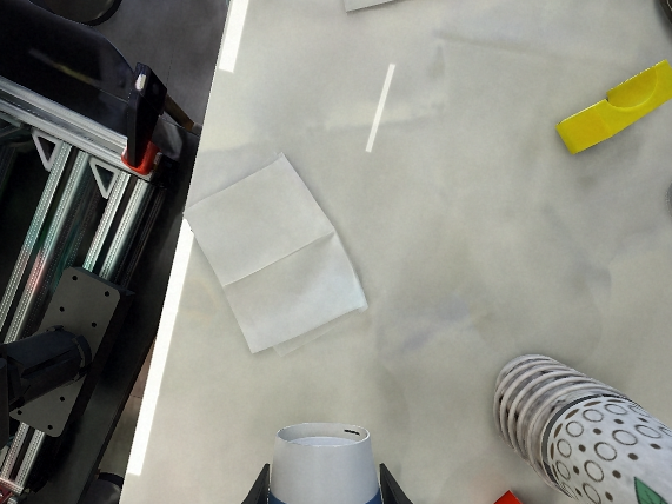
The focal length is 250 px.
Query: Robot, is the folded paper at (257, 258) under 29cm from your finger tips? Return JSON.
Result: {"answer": true}
